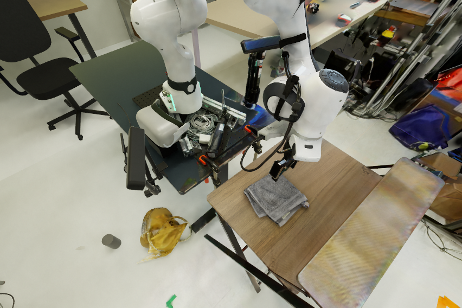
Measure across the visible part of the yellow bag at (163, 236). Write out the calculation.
Real span ≈ 30.5 cm
Opposite edges: (141, 234), (186, 240)
Span in pixels = √((186 - 141)² + (240 - 234)²) = 45 px
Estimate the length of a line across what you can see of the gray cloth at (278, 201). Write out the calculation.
Real span ≈ 18.5 cm
Opposite edges: (261, 177), (289, 217)
Span in pixels = √((289 - 261)² + (217 - 177)²) = 49 px
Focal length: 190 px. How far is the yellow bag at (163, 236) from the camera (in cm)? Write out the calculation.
Distance = focal length × real span / span in pixels = 190 × 30.5 / 45 = 128.8 cm
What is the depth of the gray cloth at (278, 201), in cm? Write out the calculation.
Distance = focal length × real span / span in pixels = 190 × 18.5 / 49 = 71.7 cm
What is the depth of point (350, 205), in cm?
74.7
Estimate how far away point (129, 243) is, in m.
1.367
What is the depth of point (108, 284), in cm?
123.4
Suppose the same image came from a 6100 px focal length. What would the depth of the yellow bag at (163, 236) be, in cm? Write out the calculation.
Distance = focal length × real span / span in pixels = 6100 × 30.5 / 45 = 4134.4 cm
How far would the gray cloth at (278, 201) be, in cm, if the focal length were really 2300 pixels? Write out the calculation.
Distance = focal length × real span / span in pixels = 2300 × 18.5 / 49 = 868.4 cm
